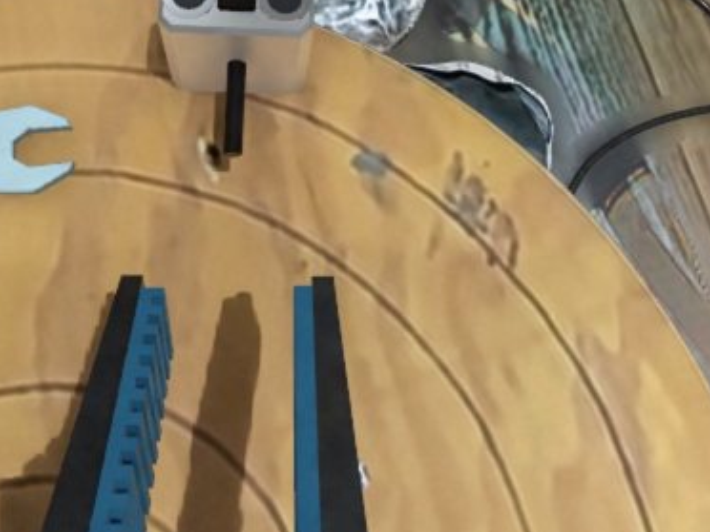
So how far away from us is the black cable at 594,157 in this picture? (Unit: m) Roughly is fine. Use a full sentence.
Seen from the camera, the black cable at 594,157 lies at a depth of 0.37 m.
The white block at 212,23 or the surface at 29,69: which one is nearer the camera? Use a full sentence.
Between the white block at 212,23 and the surface at 29,69, the one that comes first in depth is the white block at 212,23.
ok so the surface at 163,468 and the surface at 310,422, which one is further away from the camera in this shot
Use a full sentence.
Measured from the camera, the farther of the surface at 163,468 and the surface at 310,422 is the surface at 163,468.
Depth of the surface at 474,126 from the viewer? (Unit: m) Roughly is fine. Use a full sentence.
Seen from the camera, the surface at 474,126 lies at a depth of 0.21 m.
